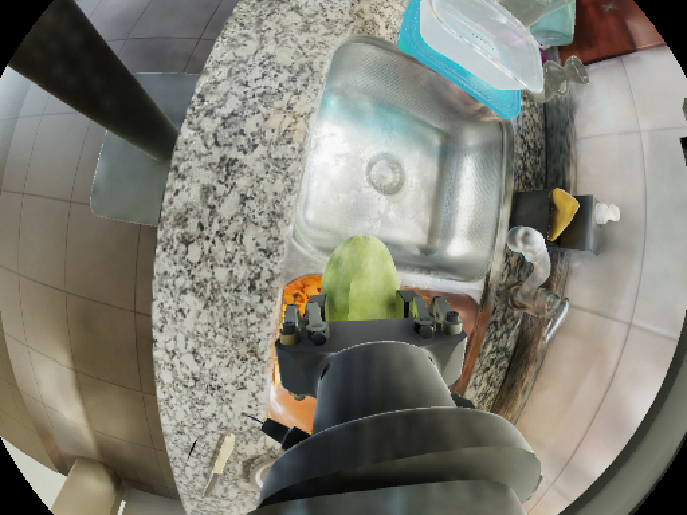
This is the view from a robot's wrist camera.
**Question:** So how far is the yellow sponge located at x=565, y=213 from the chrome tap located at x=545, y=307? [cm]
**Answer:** 14.6 cm

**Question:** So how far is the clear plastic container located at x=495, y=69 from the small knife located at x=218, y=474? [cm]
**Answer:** 74.3 cm

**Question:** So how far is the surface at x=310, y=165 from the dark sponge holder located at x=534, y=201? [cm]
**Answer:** 38.2 cm

